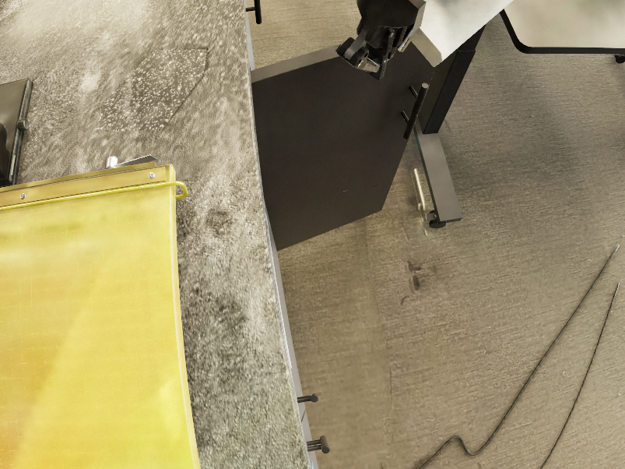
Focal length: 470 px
Query: What's the depth of the yellow paper cutter near (x=16, y=393) in this frame? Roughly is fine. Say it as you would aloud.
Result: Thirty-five centimetres.
Query: what is distance between the surface at (x=516, y=371) and the yellow paper cutter near (x=16, y=393)
Roughly is fine. Say it as you would aloud.
Result: One hundred twenty-three centimetres.
Query: Give me the range from the camera to the surface at (x=158, y=253). Roughly is fine. Say it as you would aloud.
Result: Thirty-nine centimetres.
Query: Determine whether the surface at (x=516, y=371) or the surface at (x=396, y=103) is closer to the camera.
Result: The surface at (x=396, y=103).
